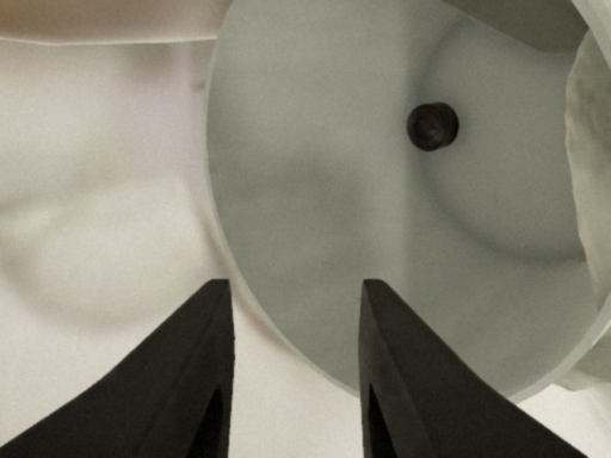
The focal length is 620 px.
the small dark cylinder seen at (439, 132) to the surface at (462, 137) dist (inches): 0.4
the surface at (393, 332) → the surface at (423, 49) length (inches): 6.5
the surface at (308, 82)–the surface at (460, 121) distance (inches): 2.4
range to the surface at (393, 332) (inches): 2.6
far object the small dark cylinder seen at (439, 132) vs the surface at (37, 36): small dark cylinder seen at (439, 132)
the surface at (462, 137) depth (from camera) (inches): 8.6
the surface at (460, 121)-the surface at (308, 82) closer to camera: surface at (308, 82)
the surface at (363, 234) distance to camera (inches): 8.1
